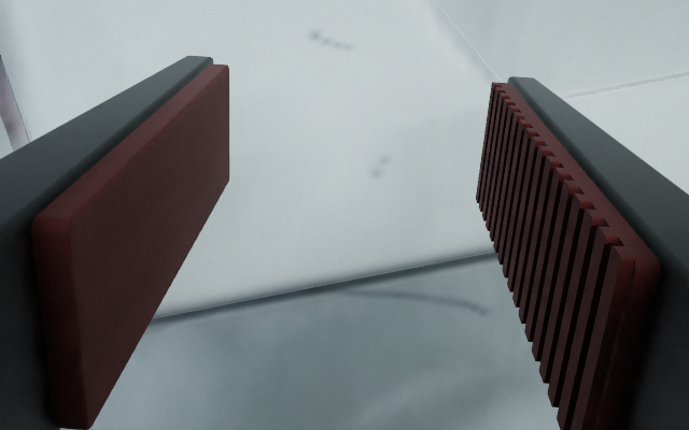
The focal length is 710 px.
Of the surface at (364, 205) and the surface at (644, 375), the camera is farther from the surface at (364, 205).
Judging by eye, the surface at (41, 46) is 0.180 m from the camera.
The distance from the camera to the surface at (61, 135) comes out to 0.075 m.
